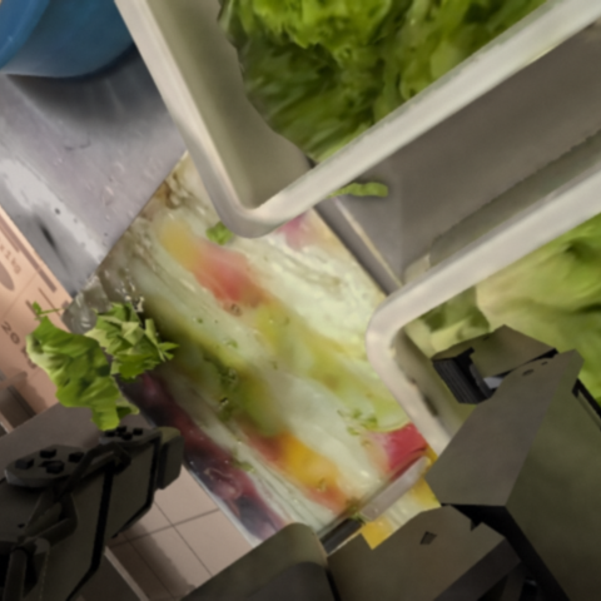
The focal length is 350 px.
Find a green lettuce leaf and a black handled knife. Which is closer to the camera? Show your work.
Green lettuce leaf: at (58, 348), depth ≈ 27.4 cm
Black handled knife: at (367, 513), depth ≈ 32.5 cm
Depths: 27.4 < 32.5
Closer: green lettuce leaf
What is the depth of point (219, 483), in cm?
39.3
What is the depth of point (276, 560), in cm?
6.4
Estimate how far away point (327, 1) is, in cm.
14.7
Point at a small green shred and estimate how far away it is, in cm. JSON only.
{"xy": [353, 190], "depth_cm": 24.7}
